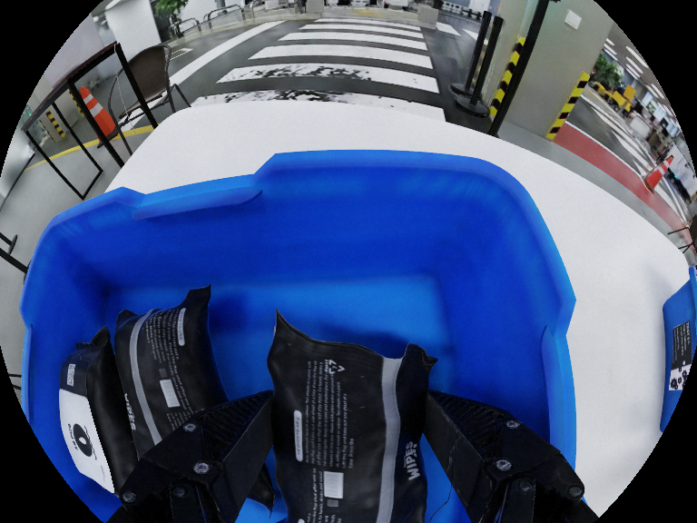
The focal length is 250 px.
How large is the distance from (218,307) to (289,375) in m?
0.076

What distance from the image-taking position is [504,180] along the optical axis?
91 millimetres

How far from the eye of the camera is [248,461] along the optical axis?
0.062 metres

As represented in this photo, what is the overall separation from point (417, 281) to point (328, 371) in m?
0.082

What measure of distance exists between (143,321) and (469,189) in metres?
0.186

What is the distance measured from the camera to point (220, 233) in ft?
0.373

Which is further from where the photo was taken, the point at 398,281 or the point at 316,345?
the point at 398,281

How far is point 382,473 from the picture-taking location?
7.5 centimetres

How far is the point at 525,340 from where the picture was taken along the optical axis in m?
0.081

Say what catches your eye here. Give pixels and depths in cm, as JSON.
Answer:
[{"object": "chair", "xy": [167, 85], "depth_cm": 100.1}, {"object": "black packet", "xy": [331, 469], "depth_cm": 7.4}, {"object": "desk", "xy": [152, 119], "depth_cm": 89.5}]

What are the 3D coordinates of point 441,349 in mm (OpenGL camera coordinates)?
(55, -52, -133)

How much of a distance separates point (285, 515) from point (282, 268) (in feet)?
0.501

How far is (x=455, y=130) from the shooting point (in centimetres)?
23.6

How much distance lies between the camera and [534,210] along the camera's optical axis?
84mm

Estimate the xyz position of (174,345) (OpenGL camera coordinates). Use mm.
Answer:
(-87, -42, -97)

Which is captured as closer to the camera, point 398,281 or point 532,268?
point 532,268

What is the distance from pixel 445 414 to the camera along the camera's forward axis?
8.0 cm

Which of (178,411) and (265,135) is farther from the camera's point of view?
(265,135)
